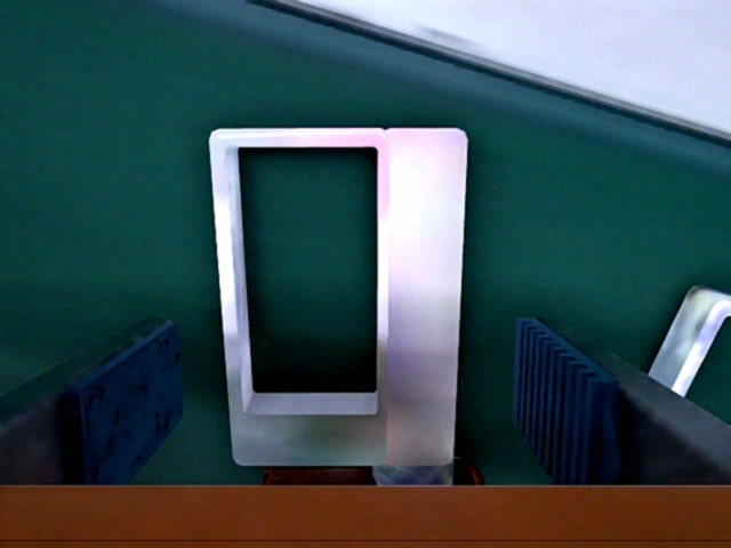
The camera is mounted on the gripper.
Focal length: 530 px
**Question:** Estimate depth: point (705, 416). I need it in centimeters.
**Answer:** The distance from the camera to point (705, 416) is 6.7 cm.

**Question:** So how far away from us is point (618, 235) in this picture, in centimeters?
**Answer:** The camera sees point (618, 235) at a depth of 14.0 cm.

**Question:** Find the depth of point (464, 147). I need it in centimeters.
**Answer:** From where the picture was taken, point (464, 147) is about 12.0 cm away.

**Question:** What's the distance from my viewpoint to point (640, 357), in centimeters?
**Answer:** The image puts point (640, 357) at a depth of 15.1 cm.

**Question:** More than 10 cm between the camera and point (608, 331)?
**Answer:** Yes

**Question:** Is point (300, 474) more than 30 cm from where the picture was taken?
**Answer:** No

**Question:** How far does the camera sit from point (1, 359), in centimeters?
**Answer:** The distance from the camera to point (1, 359) comes out to 15.2 cm.

